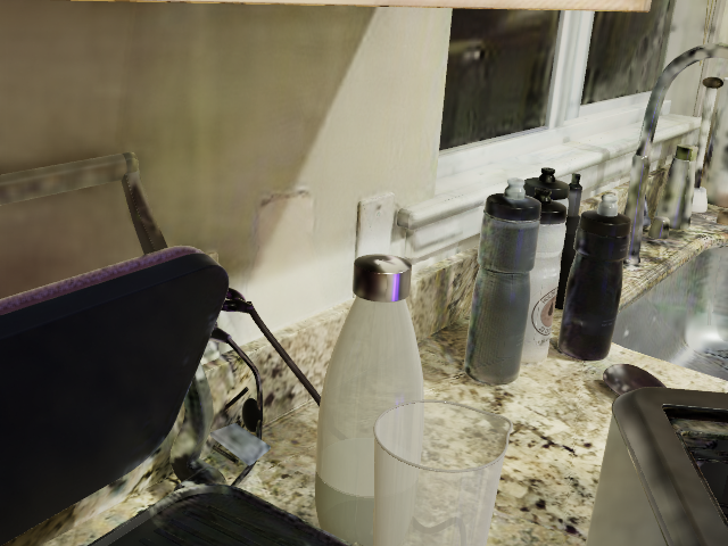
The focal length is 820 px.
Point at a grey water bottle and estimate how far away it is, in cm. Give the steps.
Location: (493, 341)
Edges: (472, 297), (528, 304)
Size in the image = sqrt((528 - 472)^2 + (304 - 297)^2) = 56 px
True size: about 7.0 cm
Distance = focal length * true size / size in the image = 820 * 7.0 / 56 = 102.5 cm
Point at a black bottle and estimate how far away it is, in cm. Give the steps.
Location: (590, 327)
Edges: (582, 360), (602, 235)
Size in the image = sqrt((602 - 582)^2 + (360 - 235)^2) = 127 px
True size: about 17.8 cm
Distance = focal length * true size / size in the image = 820 * 17.8 / 127 = 114.9 cm
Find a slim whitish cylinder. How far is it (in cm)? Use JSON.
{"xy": [705, 122], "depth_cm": 188.1}
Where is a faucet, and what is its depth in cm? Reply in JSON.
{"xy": [637, 206], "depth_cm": 151.7}
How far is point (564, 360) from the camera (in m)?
1.14
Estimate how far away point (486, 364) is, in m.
1.04
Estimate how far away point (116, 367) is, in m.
0.55
